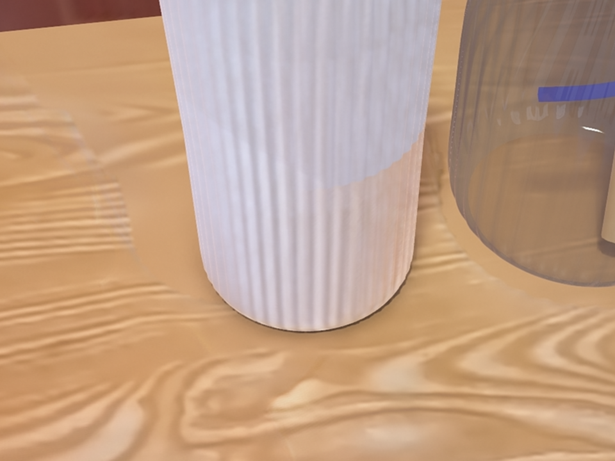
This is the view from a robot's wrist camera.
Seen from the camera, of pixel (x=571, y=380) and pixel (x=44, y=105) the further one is pixel (x=44, y=105).
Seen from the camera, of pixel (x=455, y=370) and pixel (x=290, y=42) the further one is pixel (x=455, y=370).
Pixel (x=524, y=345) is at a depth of 38.2 centimetres.
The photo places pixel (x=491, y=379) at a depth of 37.1 centimetres.
